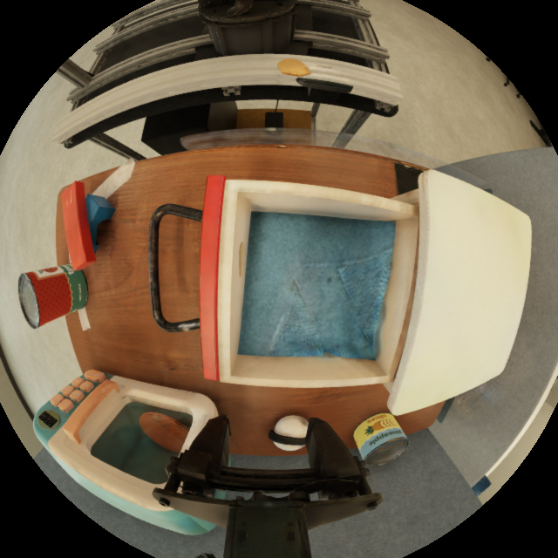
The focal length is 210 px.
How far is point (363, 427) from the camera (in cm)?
21.3
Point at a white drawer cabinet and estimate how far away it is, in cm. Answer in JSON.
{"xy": [459, 284], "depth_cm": 8.6}
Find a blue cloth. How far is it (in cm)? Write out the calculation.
Location: (340, 270)
Endpoints: (245, 282), (384, 293)
Apparent size = sqrt((384 - 245)^2 + (293 - 282)^2) = 139 px
Actual size: about 10.1 cm
Depth = focal length * actual size / apparent size = 210 * 10.1 / 139 = 15.3 cm
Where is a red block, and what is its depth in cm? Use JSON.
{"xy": [76, 207], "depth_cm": 12.7}
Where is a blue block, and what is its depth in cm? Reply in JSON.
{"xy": [98, 210], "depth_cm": 14.4}
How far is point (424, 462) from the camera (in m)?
0.175
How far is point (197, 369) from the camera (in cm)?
20.1
